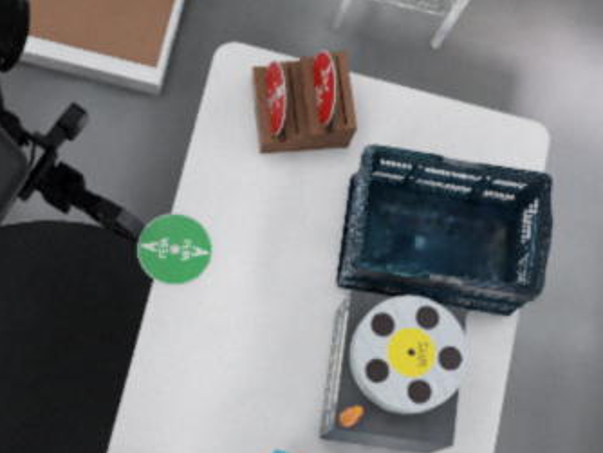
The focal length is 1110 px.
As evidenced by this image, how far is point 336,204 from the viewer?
1.873 m

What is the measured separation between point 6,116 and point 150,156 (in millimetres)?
932

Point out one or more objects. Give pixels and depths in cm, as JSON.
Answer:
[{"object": "dark plastic crate", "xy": [403, 219], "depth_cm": 187.4}, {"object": "green disc", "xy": [154, 244], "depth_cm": 181.4}, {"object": "yellow reel", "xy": [412, 351], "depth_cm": 161.1}, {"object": "player", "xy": [334, 419], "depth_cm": 161.0}]

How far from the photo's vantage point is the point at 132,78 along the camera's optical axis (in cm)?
262.2

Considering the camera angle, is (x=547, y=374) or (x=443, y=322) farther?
(x=547, y=374)

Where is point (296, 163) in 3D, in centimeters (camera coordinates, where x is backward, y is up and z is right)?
(-188.5, 10.6, -0.7)

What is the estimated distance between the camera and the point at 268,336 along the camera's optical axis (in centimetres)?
179.7

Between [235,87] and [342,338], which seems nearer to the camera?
[342,338]

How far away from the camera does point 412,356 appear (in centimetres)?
160.8

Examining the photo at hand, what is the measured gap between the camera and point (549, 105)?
280.3cm

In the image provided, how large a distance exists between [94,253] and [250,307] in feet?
1.819

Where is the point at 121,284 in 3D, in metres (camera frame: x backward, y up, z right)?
(-2.237, -0.116, -0.359)

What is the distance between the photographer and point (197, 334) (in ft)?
5.855

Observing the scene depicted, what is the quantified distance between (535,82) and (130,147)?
102.3 cm

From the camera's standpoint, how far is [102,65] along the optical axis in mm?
2620

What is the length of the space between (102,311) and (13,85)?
0.717 m

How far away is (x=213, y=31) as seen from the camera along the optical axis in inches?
108.19

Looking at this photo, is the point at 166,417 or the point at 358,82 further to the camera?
the point at 358,82
